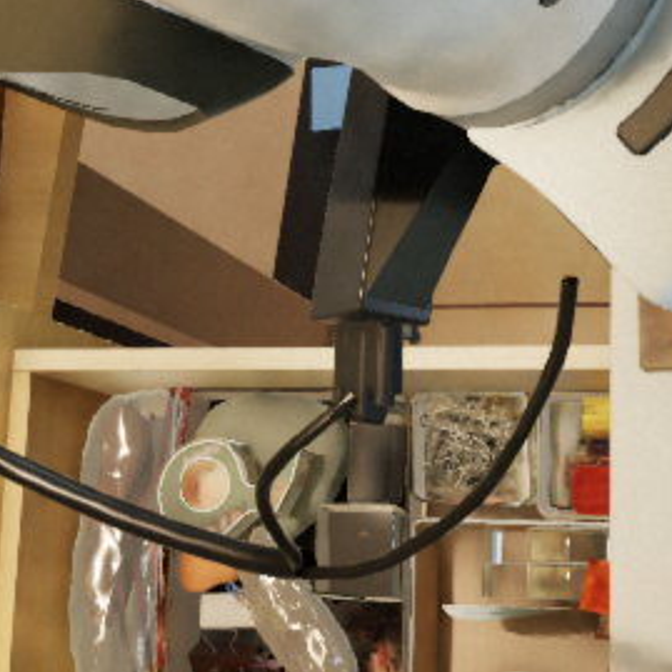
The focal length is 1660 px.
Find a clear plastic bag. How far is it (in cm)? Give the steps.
Position in the image: (98, 628)
Opposite edges: (70, 607), (161, 607)
Size in pixels = 161 - 70 = 91 px
Real size ~ 5.4 cm
Depth = focal length * real size / size in pixels = 1660 * 5.4 / 91 = 98.5 cm
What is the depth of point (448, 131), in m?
0.45
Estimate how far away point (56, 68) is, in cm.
36.4
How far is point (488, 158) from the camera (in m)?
0.45
